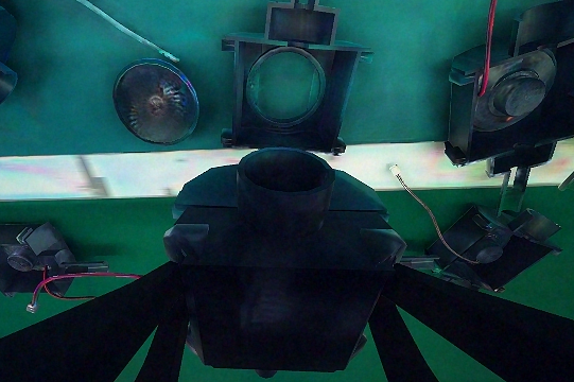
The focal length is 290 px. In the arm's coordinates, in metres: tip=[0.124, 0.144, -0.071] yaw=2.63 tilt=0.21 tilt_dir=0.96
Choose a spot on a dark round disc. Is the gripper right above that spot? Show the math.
Dark round disc: pixel (158, 116)
Going straight down, the gripper lands at: (274, 244)
Gap right in the picture ≈ -0.065 m
Gap up in the picture ≈ 0.018 m
Picture right, in the arm's axes = (cos(yaw), sin(yaw)) = (cos(2.63), sin(2.63)) = (-0.872, 0.490)
Picture up, in the arm's axes = (-sin(yaw), cos(yaw)) = (-0.490, -0.872)
Move = gap right · picture right + gap up · picture up = -0.065 · (-0.872, 0.490) + 0.018 · (-0.490, -0.872) = (0.048, -0.048) m
New position = tip + move = (0.124, 0.144) + (0.048, -0.048) = (0.172, 0.096) m
Length of the move = √(0.048² + (-0.048)²) = 0.068 m
Lined up (within 0.02 m)? 0.068 ≥ 0.02, so no
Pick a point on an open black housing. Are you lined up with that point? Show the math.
Open black housing: pixel (6, 253)
Going straight down, the gripper lands at: (274, 244)
Gap right in the picture ≈ -0.222 m
Gap up in the picture ≈ -0.104 m
Picture right, in the arm's axes = (cos(yaw), sin(yaw)) = (cos(2.63), sin(2.63)) = (-0.872, 0.490)
Picture up, in the arm's axes = (-sin(yaw), cos(yaw)) = (-0.490, -0.872)
Move = gap right · picture right + gap up · picture up = -0.222 · (-0.872, 0.490) + (-0.104) · (-0.490, -0.872) = (0.245, -0.018) m
New position = tip + move = (0.124, 0.144) + (0.245, -0.018) = (0.369, 0.126) m
Length of the move = √(0.245² + (-0.018)²) = 0.246 m
Lined up (within 0.02 m)? 0.246 ≥ 0.02, so no
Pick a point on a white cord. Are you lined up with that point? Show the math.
White cord: pixel (86, 3)
Going straight down, the gripper lands at: (274, 244)
Gap right in the picture ≈ -0.096 m
Gap up in the picture ≈ 0.072 m
Picture right, in the arm's axes = (cos(yaw), sin(yaw)) = (cos(2.63), sin(2.63)) = (-0.872, 0.490)
Picture up, in the arm's axes = (-sin(yaw), cos(yaw)) = (-0.490, -0.872)
Move = gap right · picture right + gap up · picture up = -0.096 · (-0.872, 0.490) + 0.072 · (-0.490, -0.872) = (0.048, -0.110) m
New position = tip + move = (0.124, 0.144) + (0.048, -0.110) = (0.172, 0.034) m
Length of the move = √(0.048² + (-0.110)²) = 0.120 m
Lined up (within 0.02 m)? 0.120 ≥ 0.02, so no
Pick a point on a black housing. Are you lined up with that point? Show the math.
Black housing: pixel (506, 248)
Going straight down, the gripper lands at: (274, 244)
Gap right in the picture ≈ 0.200 m
Gap up in the picture ≈ -0.092 m
Picture right, in the arm's axes = (cos(yaw), sin(yaw)) = (cos(2.63), sin(2.63)) = (-0.872, 0.490)
Picture up, in the arm's axes = (-sin(yaw), cos(yaw)) = (-0.490, -0.872)
Move = gap right · picture right + gap up · picture up = 0.200 · (-0.872, 0.490) + (-0.092) · (-0.490, -0.872) = (-0.129, 0.178) m
New position = tip + move = (0.124, 0.144) + (-0.129, 0.178) = (-0.005, 0.322) m
Length of the move = √((-0.129)² + 0.178²) = 0.220 m
Lined up (within 0.02 m)? 0.220 ≥ 0.02, so no
